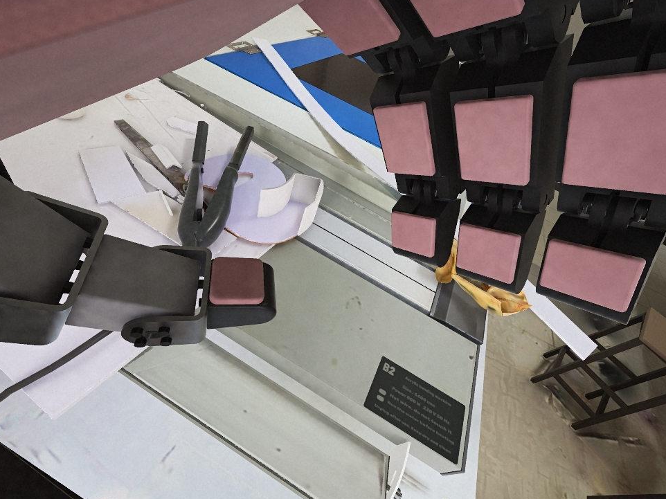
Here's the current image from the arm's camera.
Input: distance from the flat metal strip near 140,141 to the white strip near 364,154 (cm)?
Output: 42.6
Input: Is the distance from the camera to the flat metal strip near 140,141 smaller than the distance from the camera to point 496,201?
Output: No
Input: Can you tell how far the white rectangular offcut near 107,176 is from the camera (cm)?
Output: 39.7
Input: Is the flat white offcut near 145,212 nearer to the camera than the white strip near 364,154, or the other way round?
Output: flat white offcut
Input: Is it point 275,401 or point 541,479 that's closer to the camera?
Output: point 275,401
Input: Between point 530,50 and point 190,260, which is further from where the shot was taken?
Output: point 190,260
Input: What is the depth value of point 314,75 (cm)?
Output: 99.4
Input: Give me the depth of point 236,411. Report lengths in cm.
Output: 29.0
